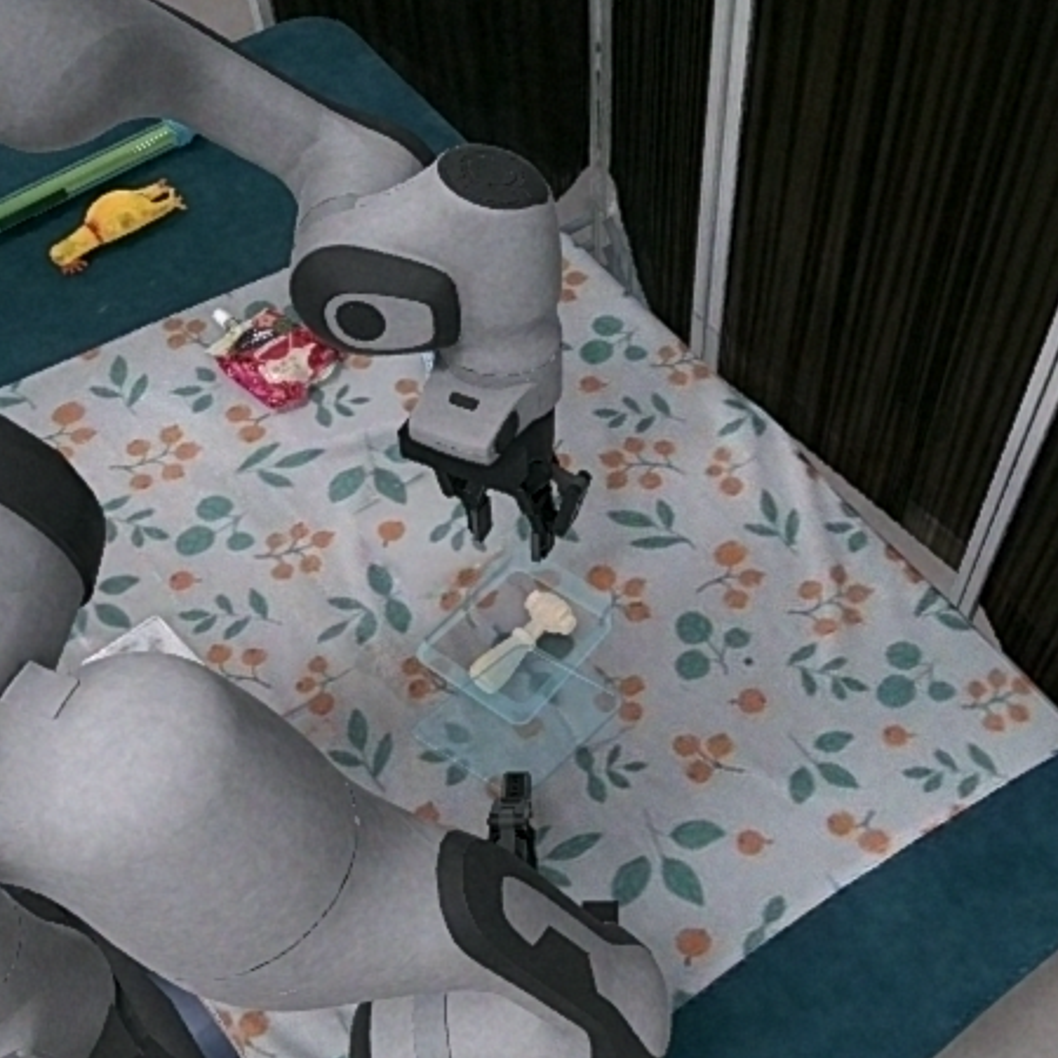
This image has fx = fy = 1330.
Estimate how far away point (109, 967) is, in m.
1.027
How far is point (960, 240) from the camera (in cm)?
147.2
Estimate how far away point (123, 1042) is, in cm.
99.6
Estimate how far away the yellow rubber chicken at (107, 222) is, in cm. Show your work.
Real size ≈ 14.8 cm
Opposite edges: (51, 256), (169, 187)
Size in pixels = sqrt((169 - 51)^2 + (256 - 187)^2) = 137 px
Depth = focal length * real size / size in pixels = 1330 * 14.8 / 137 = 143.7 cm
